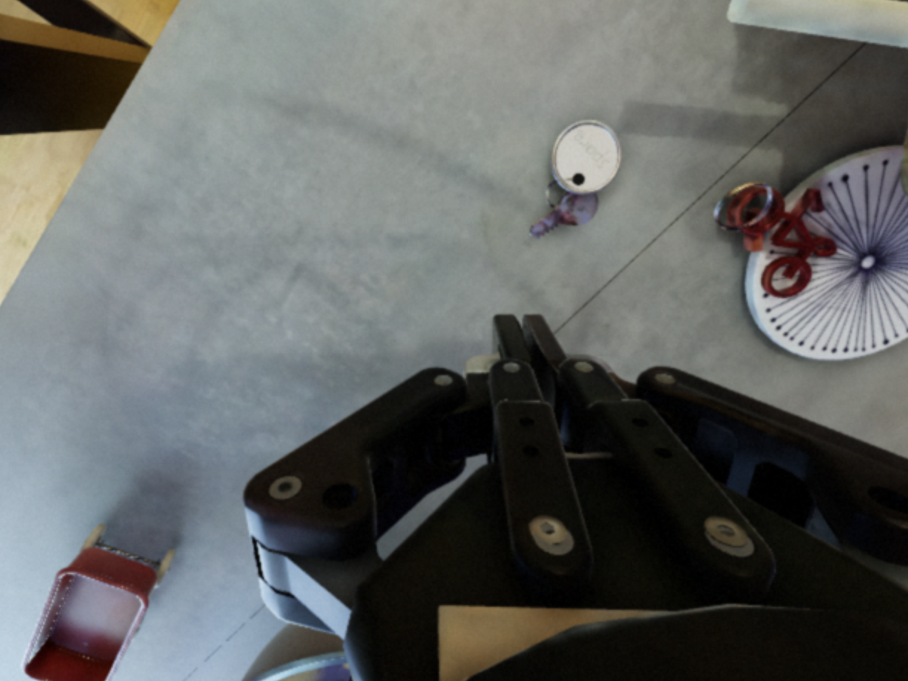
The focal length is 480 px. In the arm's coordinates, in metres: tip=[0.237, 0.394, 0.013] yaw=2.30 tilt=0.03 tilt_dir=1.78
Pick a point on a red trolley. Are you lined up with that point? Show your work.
Red trolley: pixel (100, 610)
Spot straight below the gripper: (490, 276)
Gap right in the image ≈ -0.228 m
Gap up in the image ≈ -0.194 m
Image right, in the arm's axes = (cos(yaw), sin(yaw)) = (cos(2.30), sin(2.30)) = (-0.666, 0.746)
Image up, in the arm's axes = (-sin(yaw), cos(yaw)) = (-0.746, -0.666)
Move = gap right * image right + gap up * image up = -0.228 * (-0.666, 0.746) + (-0.194) * (-0.746, -0.666) = (0.297, -0.041) m
Target = tip + move = (0.237, 0.394) + (0.297, -0.041) = (0.534, 0.353) m
Length of the move = sqrt(0.297^2 + (-0.041)^2) = 0.300 m
Lined up (within 0.02 m)? 0.300 >= 0.02, so no
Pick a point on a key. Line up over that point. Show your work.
Key: pixel (580, 159)
Spot straight below the gripper: (490, 276)
Gap right in the image ≈ 0.037 m
Gap up in the image ≈ 0.055 m
Image right, in the arm's axes = (cos(yaw), sin(yaw)) = (cos(2.30), sin(2.30)) = (-0.666, 0.746)
Image up, in the arm's axes = (-sin(yaw), cos(yaw)) = (-0.746, -0.666)
Move = gap right * image right + gap up * image up = 0.037 * (-0.666, 0.746) + 0.055 * (-0.746, -0.666) = (-0.066, -0.009) m
Target = tip + move = (0.237, 0.394) + (-0.066, -0.009) = (0.171, 0.385) m
Length of the move = sqrt((-0.066)^2 + (-0.009)^2) = 0.067 m
Lined up already (within 0.02 m)? 0.067 >= 0.02, so no
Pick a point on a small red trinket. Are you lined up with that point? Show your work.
Small red trinket: pixel (810, 196)
Spot straight below the gripper: (490, 276)
Gap right in the image ≈ 0.136 m
Gap up in the image ≈ 0.038 m
Image right, in the arm's axes = (cos(yaw), sin(yaw)) = (cos(2.30), sin(2.30)) = (-0.666, 0.746)
Image up, in the arm's axes = (-sin(yaw), cos(yaw)) = (-0.746, -0.666)
Move = gap right * image right + gap up * image up = 0.136 * (-0.666, 0.746) + 0.038 * (-0.746, -0.666) = (-0.119, 0.076) m
Target = tip + move = (0.237, 0.394) + (-0.119, 0.076) = (0.118, 0.470) m
Length of the move = sqrt((-0.119)^2 + 0.076^2) = 0.141 m
Lined up (within 0.02 m)? 0.141 >= 0.02, so no
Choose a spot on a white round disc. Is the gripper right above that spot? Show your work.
White round disc: pixel (890, 278)
Spot straight below the gripper: (490, 276)
Gap right in the image ≈ 0.189 m
Gap up in the image ≈ -0.002 m
Image right, in the arm's axes = (cos(yaw), sin(yaw)) = (cos(2.30), sin(2.30)) = (-0.666, 0.746)
Image up, in the arm's axes = (-sin(yaw), cos(yaw)) = (-0.746, -0.666)
Move = gap right * image right + gap up * image up = 0.189 * (-0.666, 0.746) + (-0.002) * (-0.746, -0.666) = (-0.124, 0.142) m
Target = tip + move = (0.237, 0.394) + (-0.124, 0.142) = (0.113, 0.536) m
Length of the move = sqrt((-0.124)^2 + 0.142^2) = 0.189 m
Lined up (within 0.02 m)? 0.189 >= 0.02, so no
